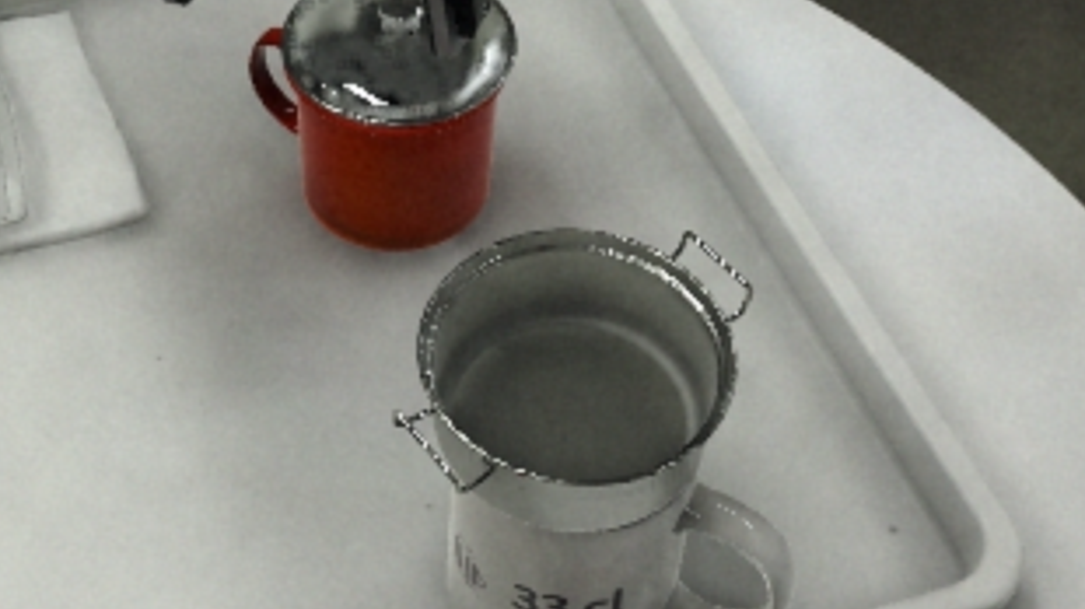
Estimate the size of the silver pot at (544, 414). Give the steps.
True size ≈ 9.9 cm
Edges: (420, 319), (724, 413)
Size in pixels = √((724 − 420)² + (413 − 319)²) = 318 px
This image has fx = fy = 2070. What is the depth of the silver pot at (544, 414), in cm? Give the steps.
Depth = focal length × true size ÷ size in pixels = 2070 × 9.9 ÷ 318 = 64.4 cm
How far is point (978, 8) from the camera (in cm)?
203.9
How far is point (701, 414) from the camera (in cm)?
67.4
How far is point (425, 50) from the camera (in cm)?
80.3
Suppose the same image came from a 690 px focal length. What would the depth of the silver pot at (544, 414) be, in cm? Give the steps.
Depth = focal length × true size ÷ size in pixels = 690 × 9.9 ÷ 318 = 21.5 cm
